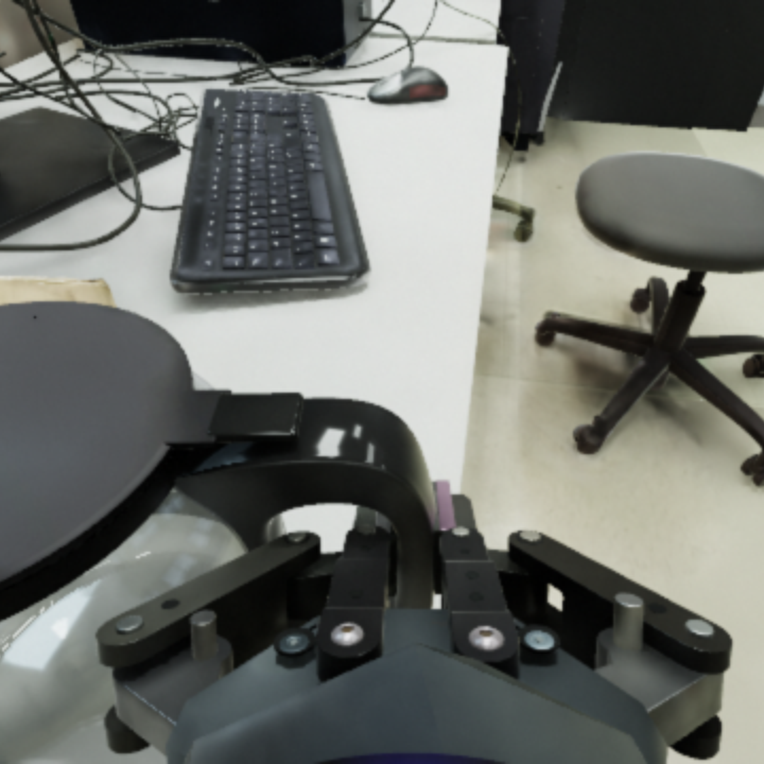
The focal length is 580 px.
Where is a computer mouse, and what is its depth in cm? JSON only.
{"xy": [402, 94], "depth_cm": 79.9}
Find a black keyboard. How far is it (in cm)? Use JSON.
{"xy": [289, 226], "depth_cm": 51.9}
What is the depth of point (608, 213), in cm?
107.3
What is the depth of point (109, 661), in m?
0.11
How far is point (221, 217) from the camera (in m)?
0.52
